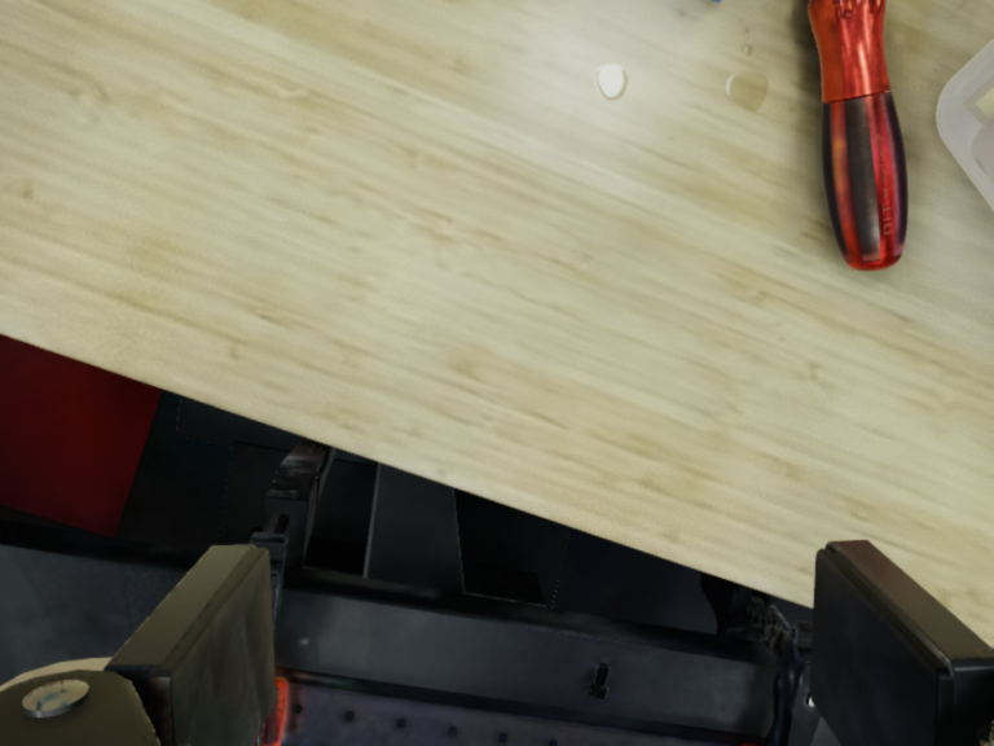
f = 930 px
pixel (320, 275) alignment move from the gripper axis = left 8 centimetres, then up 3 centimetres
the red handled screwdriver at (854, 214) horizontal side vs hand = right
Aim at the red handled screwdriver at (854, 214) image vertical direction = up
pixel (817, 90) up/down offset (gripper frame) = up 11 centimetres
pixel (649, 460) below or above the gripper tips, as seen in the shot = above
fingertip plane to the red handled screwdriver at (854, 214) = 26 centimetres
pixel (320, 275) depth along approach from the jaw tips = 27 centimetres
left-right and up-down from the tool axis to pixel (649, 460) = right 6 centimetres, then down 5 centimetres
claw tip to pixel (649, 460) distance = 30 centimetres
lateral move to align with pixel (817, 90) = right 13 centimetres
